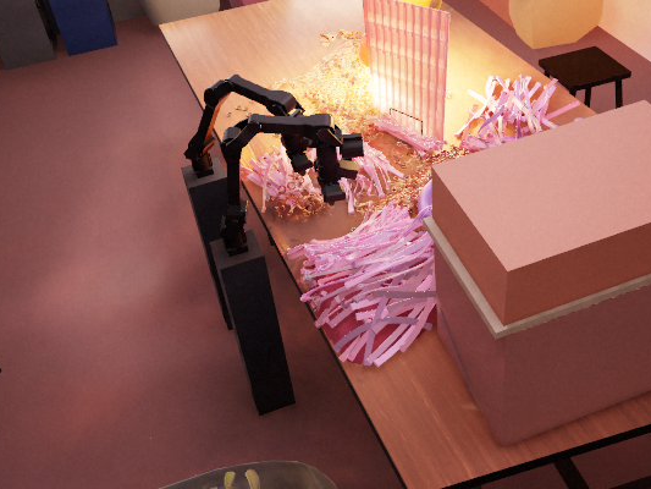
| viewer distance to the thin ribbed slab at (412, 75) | 2.44 m. |
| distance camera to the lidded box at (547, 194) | 1.42 m. |
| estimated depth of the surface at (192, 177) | 2.54 m. |
